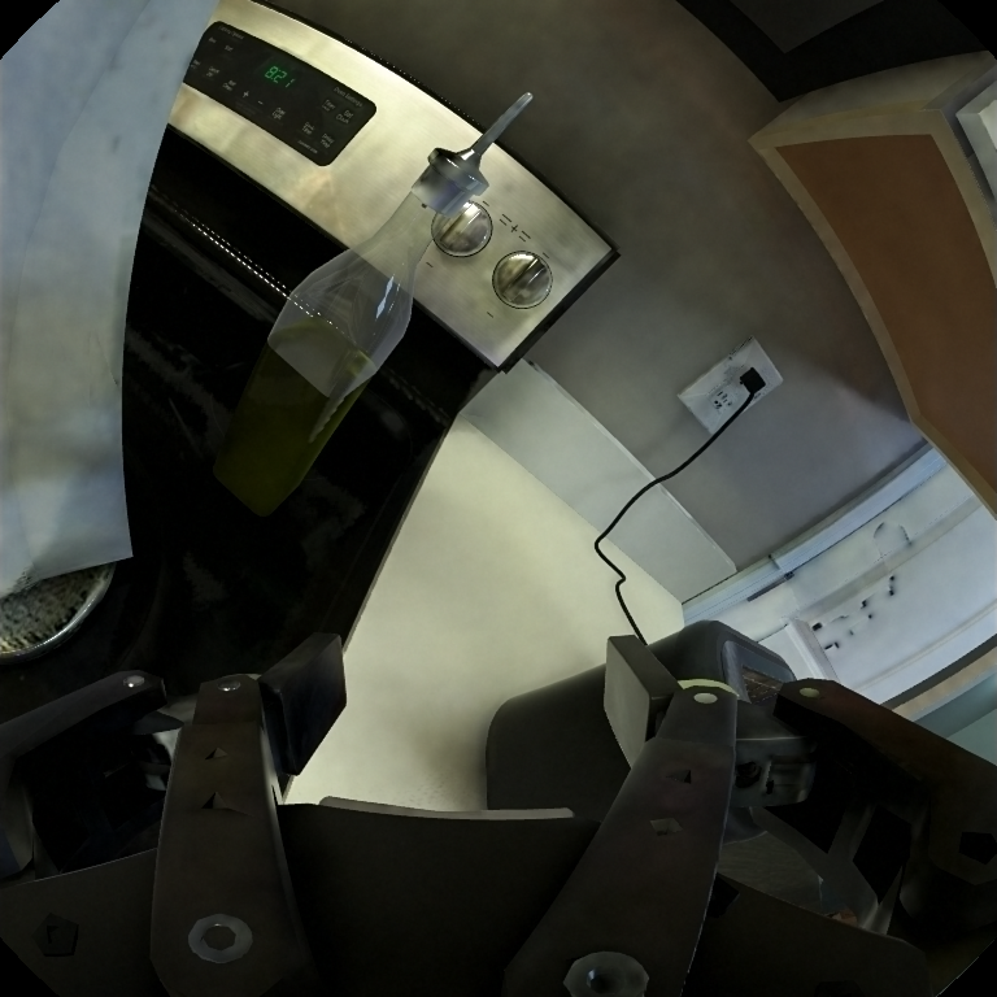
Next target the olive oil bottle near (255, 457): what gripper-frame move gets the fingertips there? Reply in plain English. To get to the olive oil bottle near (255, 457): 14.9 cm left, 6.9 cm up and 14.7 cm forward.
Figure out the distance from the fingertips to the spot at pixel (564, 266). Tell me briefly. 35.6 cm, roughly.
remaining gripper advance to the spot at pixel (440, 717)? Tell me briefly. 18.9 cm along the approach axis.
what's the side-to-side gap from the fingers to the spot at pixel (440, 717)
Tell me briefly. 3.6 cm left, more or less.
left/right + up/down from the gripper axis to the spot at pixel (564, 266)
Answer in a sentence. To center the spot at pixel (564, 266) on the tool axis, the gripper moves 6.4 cm right and 24.4 cm up.
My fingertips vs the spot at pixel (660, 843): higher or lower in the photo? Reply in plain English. In the photo, the fingertips appear higher than the spot at pixel (660, 843).
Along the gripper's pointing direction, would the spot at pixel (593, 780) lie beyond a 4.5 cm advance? Yep
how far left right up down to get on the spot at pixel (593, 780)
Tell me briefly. 6.3 cm right and 12.3 cm down, roughly.
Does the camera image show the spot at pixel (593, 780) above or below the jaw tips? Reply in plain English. The spot at pixel (593, 780) appears below the jaw tips in the camera image.
